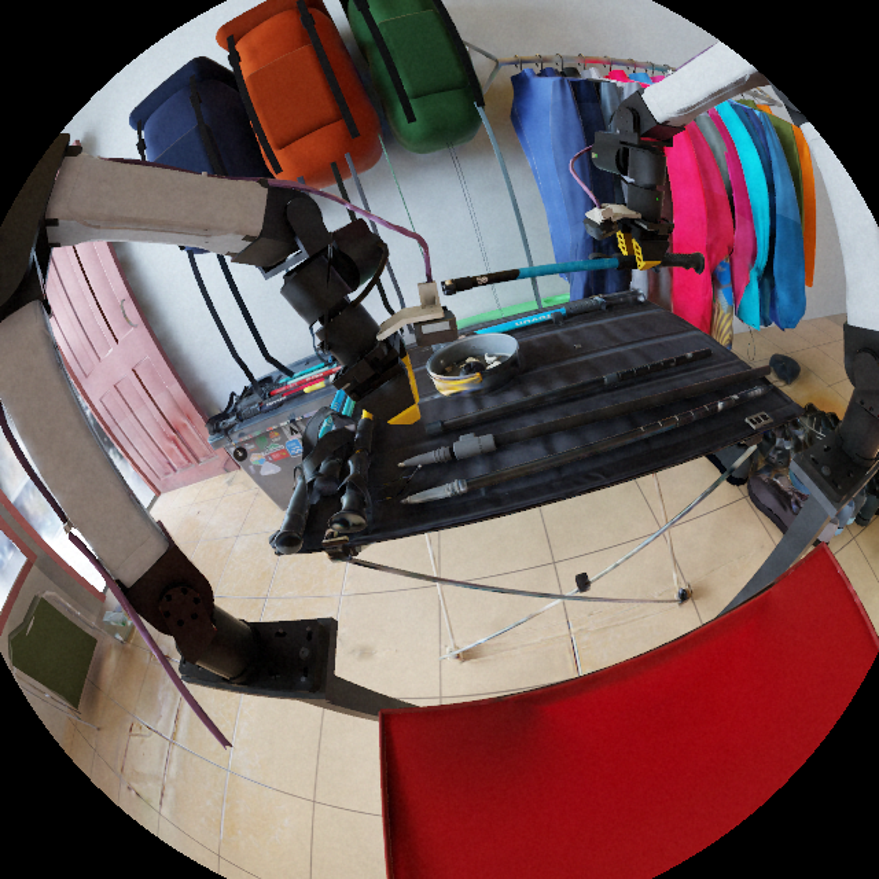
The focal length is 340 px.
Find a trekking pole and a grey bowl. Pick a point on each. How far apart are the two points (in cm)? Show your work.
Trekking pole: pixel (287, 541), depth ≈ 34.2 cm
Grey bowl: pixel (499, 375), depth ≈ 48.6 cm
Difference across the image ≈ 33.4 cm
Depth difference = 48.6 - 34.2 = 14.4 cm
Straight-line distance = √(difference across the image² + depth difference²) = √(33.4² + 14.4²) = 36.4 cm
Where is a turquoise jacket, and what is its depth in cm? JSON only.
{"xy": [746, 309], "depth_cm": 62.0}
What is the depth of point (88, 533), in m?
0.127
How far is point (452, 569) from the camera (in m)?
0.847
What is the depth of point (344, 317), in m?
0.296
